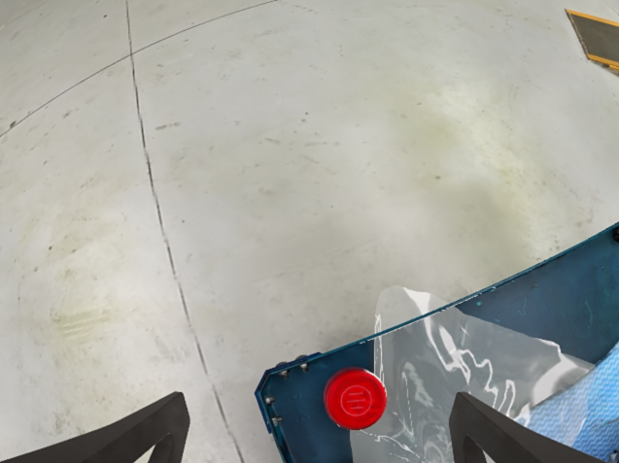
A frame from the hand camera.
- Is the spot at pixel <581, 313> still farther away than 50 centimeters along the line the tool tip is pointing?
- No
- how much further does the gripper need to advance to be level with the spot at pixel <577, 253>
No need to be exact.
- 26 centimeters
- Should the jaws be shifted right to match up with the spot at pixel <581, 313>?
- Yes
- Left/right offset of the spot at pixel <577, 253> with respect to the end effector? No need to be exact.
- 31 centimeters right
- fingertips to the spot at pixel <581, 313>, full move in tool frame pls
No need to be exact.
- 30 centimeters right, 8 centimeters down and 22 centimeters forward
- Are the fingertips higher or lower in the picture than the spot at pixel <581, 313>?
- Lower
